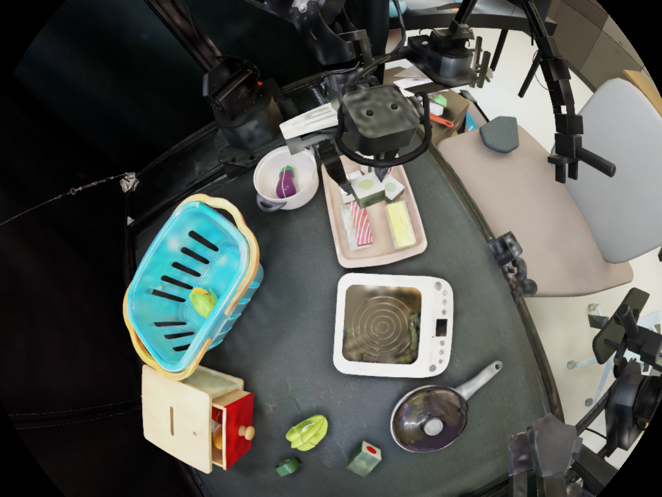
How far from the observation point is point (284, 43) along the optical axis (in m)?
0.464

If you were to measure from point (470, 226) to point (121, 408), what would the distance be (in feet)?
2.392

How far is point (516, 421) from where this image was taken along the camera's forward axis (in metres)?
0.285

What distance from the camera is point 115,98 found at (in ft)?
1.120

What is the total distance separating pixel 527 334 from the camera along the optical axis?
1.084 ft

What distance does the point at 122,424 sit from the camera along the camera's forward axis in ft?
0.870

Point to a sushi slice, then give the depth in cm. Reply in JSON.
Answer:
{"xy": [366, 193], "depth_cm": 30.9}

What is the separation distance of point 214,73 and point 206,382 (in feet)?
1.714

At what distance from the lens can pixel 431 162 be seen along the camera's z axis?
0.448 m

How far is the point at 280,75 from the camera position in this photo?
0.575 m

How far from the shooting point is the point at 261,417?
1.183ft

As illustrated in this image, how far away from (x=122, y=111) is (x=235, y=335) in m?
0.581

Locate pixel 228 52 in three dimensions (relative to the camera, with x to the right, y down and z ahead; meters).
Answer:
(-0.250, -0.478, 0.443)

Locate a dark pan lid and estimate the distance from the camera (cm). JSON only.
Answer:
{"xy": [441, 409], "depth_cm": 28.7}

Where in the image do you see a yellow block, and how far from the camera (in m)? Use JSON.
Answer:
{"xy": [401, 226], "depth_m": 0.384}

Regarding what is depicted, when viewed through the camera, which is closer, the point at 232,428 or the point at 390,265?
the point at 232,428

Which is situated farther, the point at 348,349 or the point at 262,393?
the point at 262,393

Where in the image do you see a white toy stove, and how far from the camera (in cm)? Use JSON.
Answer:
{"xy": [406, 340], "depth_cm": 33.6}

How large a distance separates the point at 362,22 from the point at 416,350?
739mm

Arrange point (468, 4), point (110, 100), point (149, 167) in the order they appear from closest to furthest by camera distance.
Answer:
1. point (468, 4)
2. point (110, 100)
3. point (149, 167)

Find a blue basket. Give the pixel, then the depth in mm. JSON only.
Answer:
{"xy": [240, 277], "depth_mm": 298}

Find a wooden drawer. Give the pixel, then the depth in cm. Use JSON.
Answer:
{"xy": [187, 408], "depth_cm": 27.4}

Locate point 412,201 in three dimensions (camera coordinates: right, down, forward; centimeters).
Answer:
(14.2, -8.2, 41.7)
